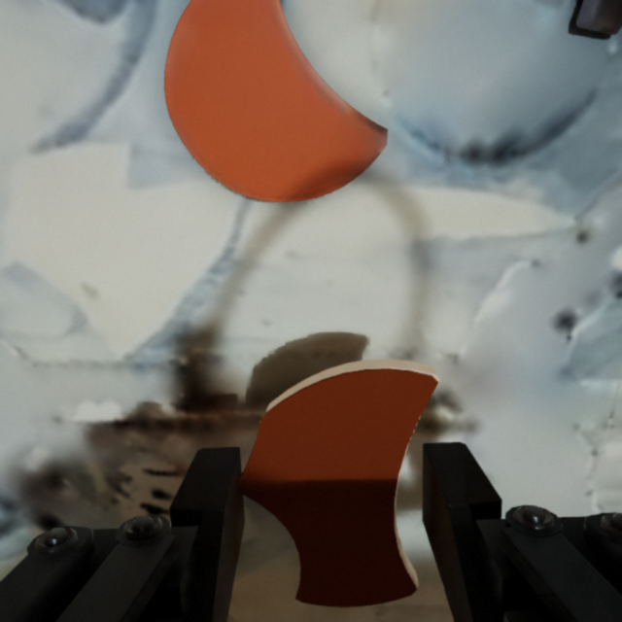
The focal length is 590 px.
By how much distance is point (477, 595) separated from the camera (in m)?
0.074

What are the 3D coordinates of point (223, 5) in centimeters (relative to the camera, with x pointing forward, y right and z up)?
(12.0, -1.8, 6.2)

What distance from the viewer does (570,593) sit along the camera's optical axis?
62 mm

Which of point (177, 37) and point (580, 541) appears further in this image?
point (177, 37)

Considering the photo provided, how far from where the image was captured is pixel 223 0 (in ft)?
0.394

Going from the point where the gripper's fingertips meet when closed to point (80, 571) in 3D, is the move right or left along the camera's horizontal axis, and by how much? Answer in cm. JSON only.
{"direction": "left", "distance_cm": 3.2}

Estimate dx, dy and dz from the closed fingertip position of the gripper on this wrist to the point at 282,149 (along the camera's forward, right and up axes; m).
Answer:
(0.027, -0.010, 0.066)

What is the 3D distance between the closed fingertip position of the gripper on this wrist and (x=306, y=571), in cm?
1.8

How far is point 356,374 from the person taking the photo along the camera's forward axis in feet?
0.308

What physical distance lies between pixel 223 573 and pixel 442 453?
0.040 m

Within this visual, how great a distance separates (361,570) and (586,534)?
0.150 ft

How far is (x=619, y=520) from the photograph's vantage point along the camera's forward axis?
71 mm

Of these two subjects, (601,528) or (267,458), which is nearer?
(601,528)

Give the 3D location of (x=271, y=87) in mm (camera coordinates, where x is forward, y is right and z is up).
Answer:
(126, -8, 47)

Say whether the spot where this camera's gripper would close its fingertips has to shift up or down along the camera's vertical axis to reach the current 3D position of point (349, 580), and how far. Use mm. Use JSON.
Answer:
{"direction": "down", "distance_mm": 18}

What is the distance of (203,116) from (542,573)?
0.349 ft

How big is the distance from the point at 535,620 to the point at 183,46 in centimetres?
11.8

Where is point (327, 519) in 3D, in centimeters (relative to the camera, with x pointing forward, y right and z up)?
(10.3, 0.3, -3.6)

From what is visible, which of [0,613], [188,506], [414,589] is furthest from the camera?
[414,589]

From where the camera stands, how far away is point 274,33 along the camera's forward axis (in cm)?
12.2

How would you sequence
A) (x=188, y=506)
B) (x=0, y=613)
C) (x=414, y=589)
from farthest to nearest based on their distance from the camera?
(x=414, y=589) → (x=188, y=506) → (x=0, y=613)

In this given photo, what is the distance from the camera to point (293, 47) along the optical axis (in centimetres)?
12.3

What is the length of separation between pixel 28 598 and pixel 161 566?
0.014 m

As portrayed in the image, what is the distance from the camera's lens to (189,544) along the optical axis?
0.077m

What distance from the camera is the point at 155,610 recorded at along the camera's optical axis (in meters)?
0.070

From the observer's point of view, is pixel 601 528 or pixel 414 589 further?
pixel 414 589

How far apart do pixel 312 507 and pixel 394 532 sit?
0.050 feet
